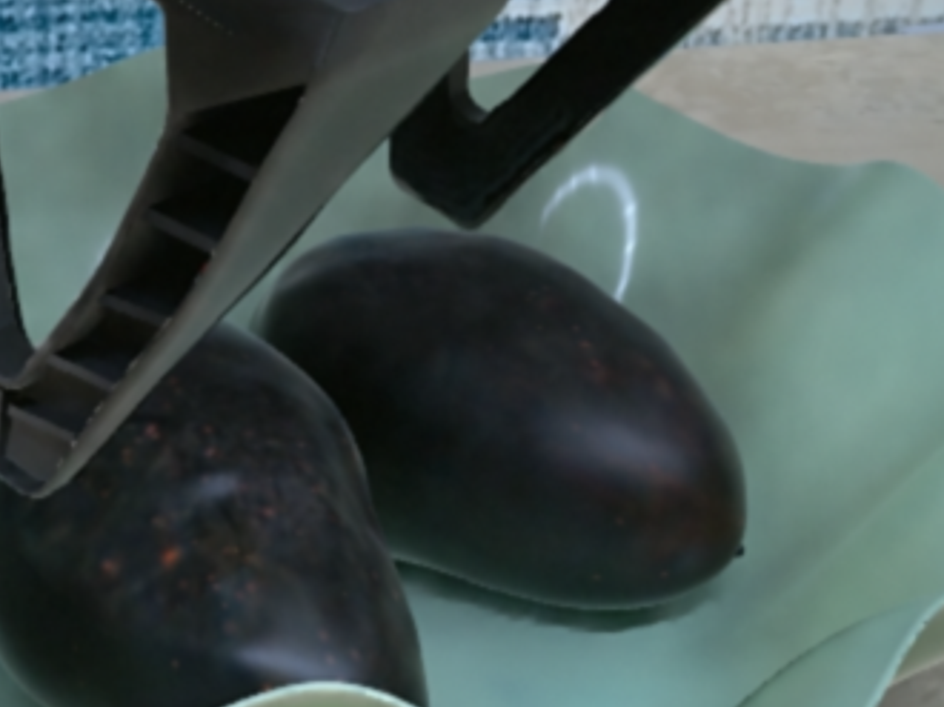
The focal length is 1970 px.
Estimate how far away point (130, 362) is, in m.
0.17
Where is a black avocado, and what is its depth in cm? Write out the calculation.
Pixel: (536, 425)
Edges: (392, 229), (635, 606)
Size in pixels = √((635 - 392)² + (606 - 229)²) = 449 px
Physical size ≈ 7.6 cm
Distance from the camera = focal length × physical size / size in pixels = 1970 × 7.6 / 449 = 33.3 cm
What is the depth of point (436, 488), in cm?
31.4
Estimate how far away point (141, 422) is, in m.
0.27
